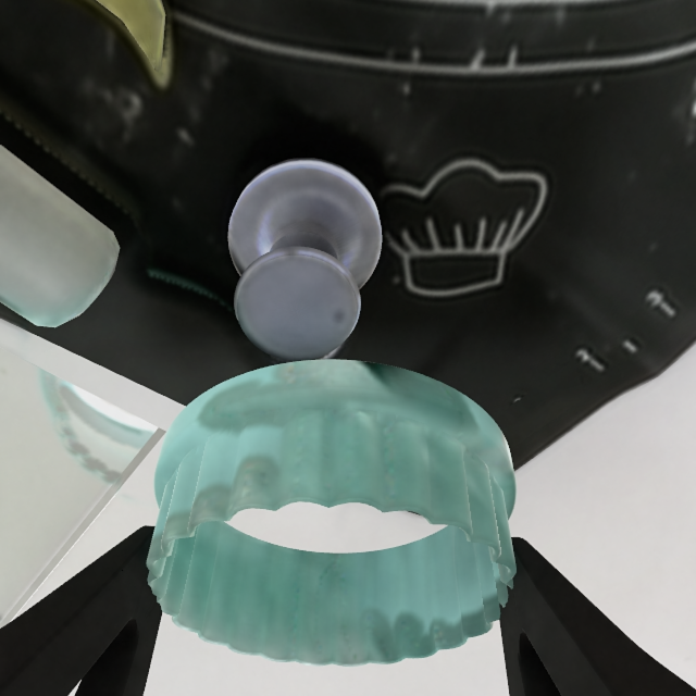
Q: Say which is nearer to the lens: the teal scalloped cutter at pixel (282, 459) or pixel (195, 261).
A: the teal scalloped cutter at pixel (282, 459)
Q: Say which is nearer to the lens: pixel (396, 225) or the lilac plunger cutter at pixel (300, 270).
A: the lilac plunger cutter at pixel (300, 270)
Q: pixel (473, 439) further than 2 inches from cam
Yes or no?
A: yes
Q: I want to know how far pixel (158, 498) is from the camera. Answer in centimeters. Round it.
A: 11 centimeters
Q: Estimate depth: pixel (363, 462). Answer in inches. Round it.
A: 3 inches
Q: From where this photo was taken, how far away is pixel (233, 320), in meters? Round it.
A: 0.16 meters
